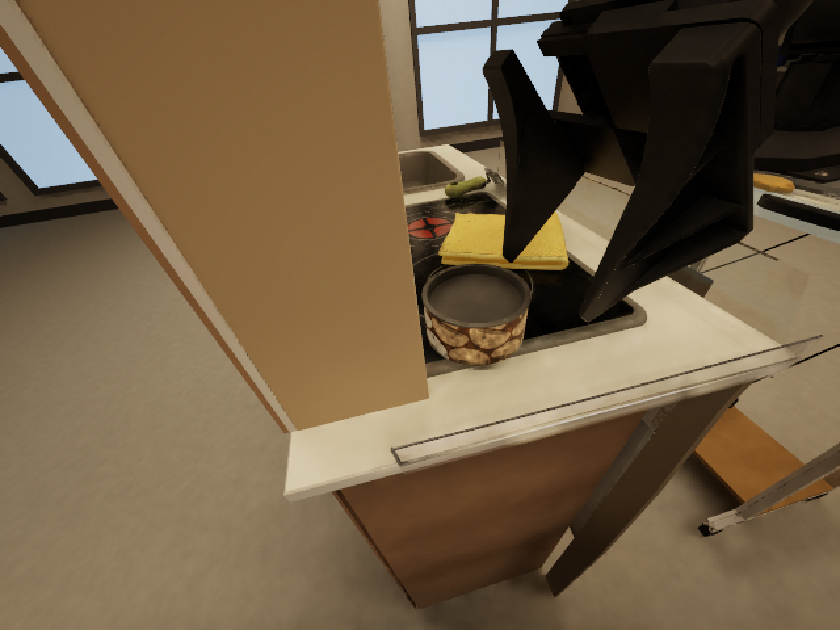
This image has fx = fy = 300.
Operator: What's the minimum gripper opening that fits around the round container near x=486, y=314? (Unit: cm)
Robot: about 6 centimeters
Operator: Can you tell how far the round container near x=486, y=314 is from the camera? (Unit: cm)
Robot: about 18 centimeters
